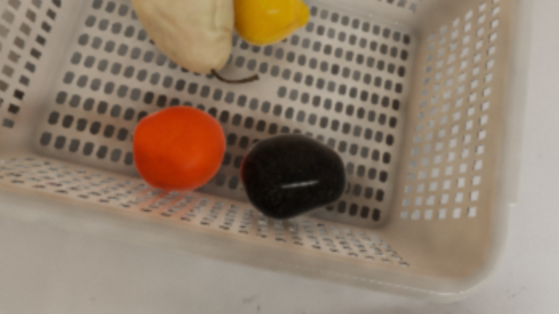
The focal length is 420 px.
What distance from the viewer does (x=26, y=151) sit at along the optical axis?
31.0 centimetres

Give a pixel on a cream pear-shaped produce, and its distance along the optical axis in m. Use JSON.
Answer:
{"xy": [201, 12], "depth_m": 0.283}

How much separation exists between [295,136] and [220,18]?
0.309 ft

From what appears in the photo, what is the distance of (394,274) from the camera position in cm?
21.6

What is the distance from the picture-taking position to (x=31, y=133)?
12.58 inches

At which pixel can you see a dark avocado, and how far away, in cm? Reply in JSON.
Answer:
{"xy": [268, 173], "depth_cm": 26.9}

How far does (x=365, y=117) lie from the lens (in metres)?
0.34

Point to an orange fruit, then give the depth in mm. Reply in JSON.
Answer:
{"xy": [175, 140], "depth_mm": 277}

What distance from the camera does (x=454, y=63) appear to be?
12.02 inches

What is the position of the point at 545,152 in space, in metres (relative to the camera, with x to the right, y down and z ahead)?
(0.245, -0.004, 0.354)

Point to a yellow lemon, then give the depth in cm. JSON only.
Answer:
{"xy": [269, 15], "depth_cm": 29.9}

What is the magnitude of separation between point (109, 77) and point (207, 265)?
0.16 m

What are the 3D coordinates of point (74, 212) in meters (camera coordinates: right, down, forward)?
(-0.093, 0.026, 0.211)

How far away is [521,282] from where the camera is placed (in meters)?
0.33

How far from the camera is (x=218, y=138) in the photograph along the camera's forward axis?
0.965 ft

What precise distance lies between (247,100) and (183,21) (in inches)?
3.03

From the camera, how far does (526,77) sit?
24.6 cm
